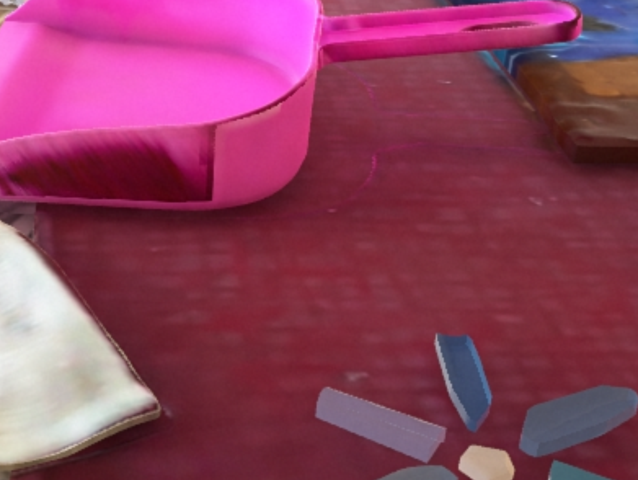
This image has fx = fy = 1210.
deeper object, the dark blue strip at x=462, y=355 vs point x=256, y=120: point x=256, y=120
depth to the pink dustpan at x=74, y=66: 40.4 cm
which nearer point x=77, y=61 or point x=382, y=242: point x=382, y=242
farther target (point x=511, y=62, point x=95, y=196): point x=511, y=62
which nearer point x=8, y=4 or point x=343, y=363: point x=343, y=363
